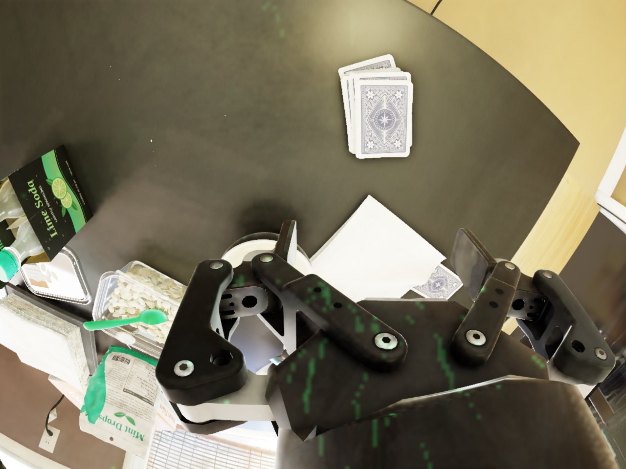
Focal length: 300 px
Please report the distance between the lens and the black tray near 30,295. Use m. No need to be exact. approximately 0.37 m
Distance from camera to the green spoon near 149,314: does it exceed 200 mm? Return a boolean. true
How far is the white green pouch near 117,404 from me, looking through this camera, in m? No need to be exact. approximately 0.39 m
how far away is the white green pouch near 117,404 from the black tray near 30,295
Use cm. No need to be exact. approximately 25 cm
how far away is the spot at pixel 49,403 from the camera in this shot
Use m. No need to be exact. approximately 0.81 m
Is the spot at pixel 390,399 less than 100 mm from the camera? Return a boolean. true
